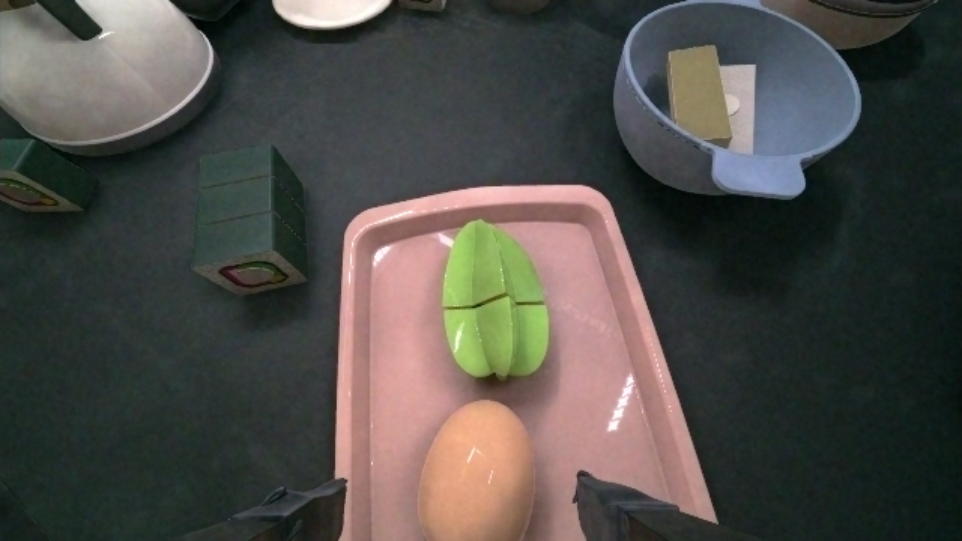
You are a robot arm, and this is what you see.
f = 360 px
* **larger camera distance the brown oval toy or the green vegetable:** the green vegetable
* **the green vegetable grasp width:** 46mm
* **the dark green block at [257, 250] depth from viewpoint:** 163mm
